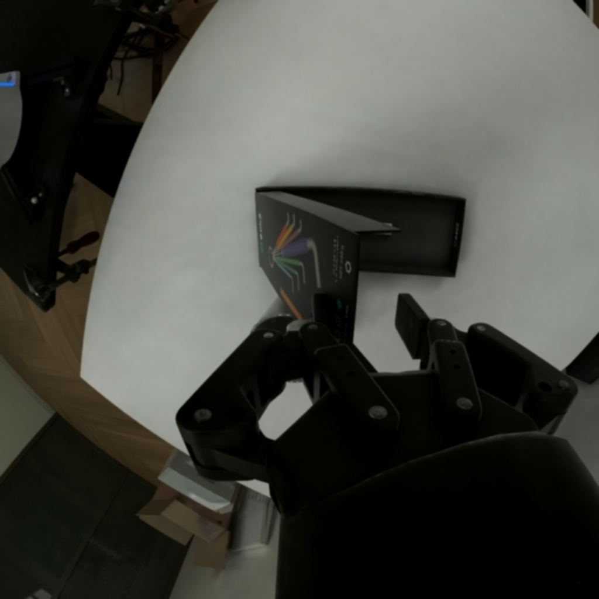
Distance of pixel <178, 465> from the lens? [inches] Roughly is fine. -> Roughly 46 inches
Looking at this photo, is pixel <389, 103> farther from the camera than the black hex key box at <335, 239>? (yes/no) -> Yes
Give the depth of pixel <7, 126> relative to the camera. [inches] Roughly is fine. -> Roughly 9 inches
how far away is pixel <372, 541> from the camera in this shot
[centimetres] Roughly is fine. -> Roughly 3 centimetres
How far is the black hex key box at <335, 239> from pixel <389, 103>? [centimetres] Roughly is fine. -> Roughly 26 centimetres
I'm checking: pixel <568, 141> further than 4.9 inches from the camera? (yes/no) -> Yes
